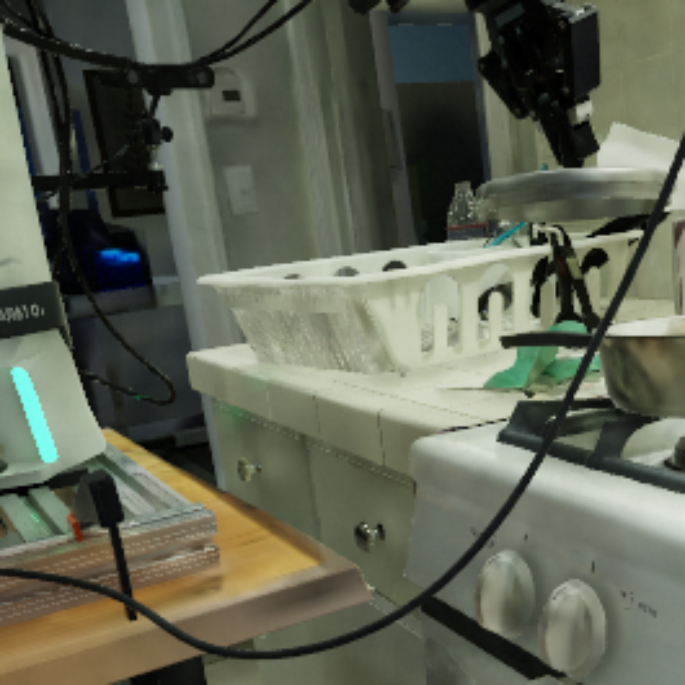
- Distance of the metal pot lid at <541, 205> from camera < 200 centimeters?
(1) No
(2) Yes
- (2) Yes
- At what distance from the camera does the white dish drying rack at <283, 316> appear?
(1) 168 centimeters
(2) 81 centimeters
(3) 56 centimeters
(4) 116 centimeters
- (4) 116 centimeters
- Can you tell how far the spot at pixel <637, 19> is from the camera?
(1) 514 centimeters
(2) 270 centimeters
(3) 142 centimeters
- (3) 142 centimeters
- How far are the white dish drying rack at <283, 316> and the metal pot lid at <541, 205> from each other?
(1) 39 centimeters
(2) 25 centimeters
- (1) 39 centimeters
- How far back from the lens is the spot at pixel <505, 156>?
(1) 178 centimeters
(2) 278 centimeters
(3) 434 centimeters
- (1) 178 centimeters
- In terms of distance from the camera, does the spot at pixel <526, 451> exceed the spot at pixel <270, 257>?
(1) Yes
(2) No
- (2) No
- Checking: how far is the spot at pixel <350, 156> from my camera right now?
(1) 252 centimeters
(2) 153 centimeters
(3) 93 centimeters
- (1) 252 centimeters
